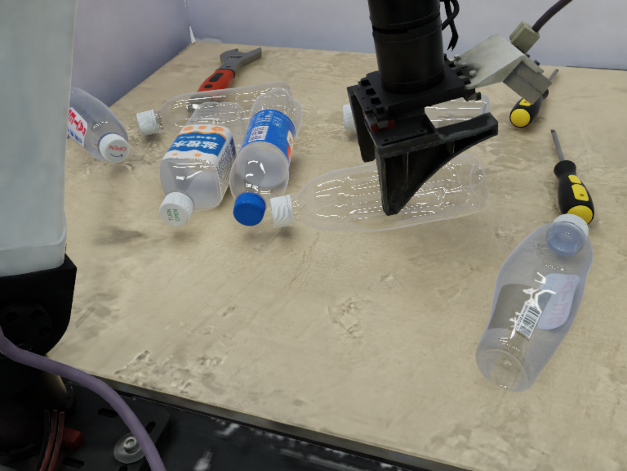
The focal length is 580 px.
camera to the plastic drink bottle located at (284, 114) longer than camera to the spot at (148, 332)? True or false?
true
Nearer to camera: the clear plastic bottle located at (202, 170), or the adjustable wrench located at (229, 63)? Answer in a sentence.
It looks like the clear plastic bottle is nearer.
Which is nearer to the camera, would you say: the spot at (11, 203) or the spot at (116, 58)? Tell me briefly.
The spot at (11, 203), I think.
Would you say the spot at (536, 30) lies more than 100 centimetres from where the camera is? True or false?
false
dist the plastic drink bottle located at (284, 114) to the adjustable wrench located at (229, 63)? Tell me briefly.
29.0 centimetres or so.
